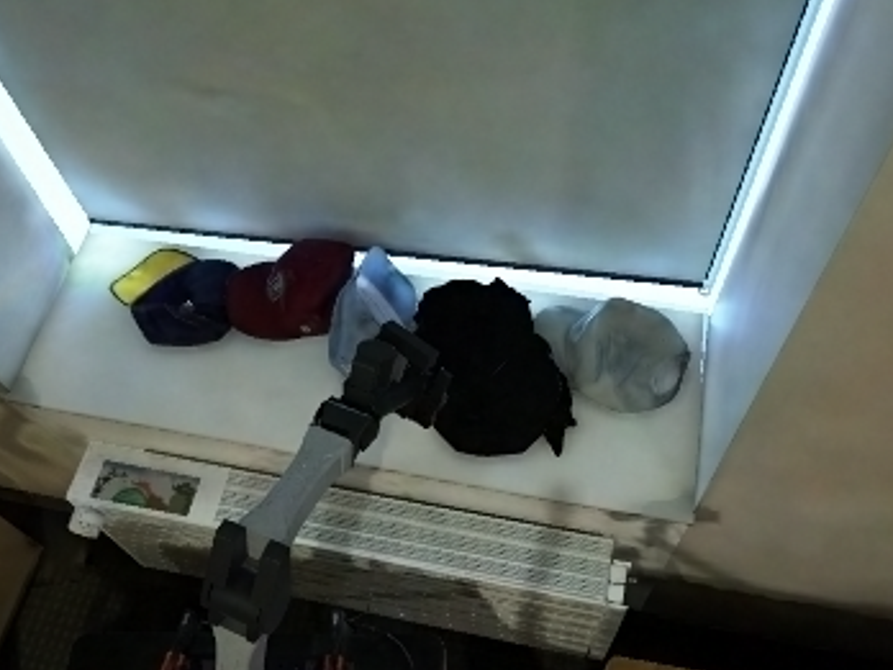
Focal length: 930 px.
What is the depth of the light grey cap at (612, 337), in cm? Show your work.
True size ≈ 18.9 cm
Edges: (592, 400), (626, 297)
Size in the image = √((626 - 592)² + (400 - 297)²) = 108 px
Distance from the camera = focal length · true size / size in the image = 930 · 18.9 / 108 = 162.8 cm
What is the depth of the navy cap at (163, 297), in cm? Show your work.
True size ≈ 21.4 cm
Edges: (110, 290), (225, 305)
Size in the image = √((225 - 110)² + (305 - 290)²) = 116 px
Distance from the camera = focal length · true size / size in the image = 930 · 21.4 / 116 = 171.6 cm
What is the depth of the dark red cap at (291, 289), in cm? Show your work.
True size ≈ 17.0 cm
Edges: (291, 246), (291, 338)
Size in the image = 338 - 246 = 92 px
Distance from the camera = focal length · true size / size in the image = 930 · 17.0 / 92 = 171.8 cm
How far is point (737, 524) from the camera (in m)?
1.504
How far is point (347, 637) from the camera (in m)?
1.465
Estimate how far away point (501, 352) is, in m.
1.607
